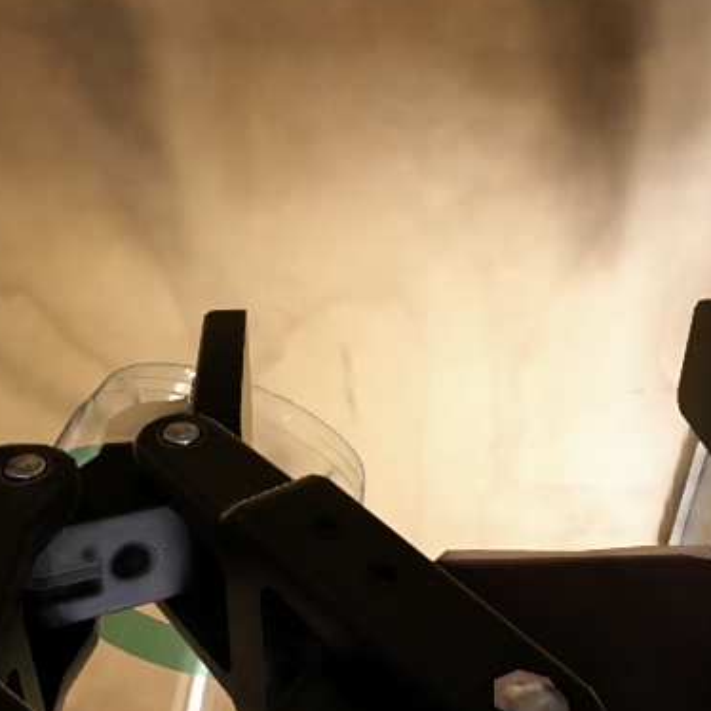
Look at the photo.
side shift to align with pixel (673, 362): 5.1 cm to the right.
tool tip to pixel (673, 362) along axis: 2.2 cm.
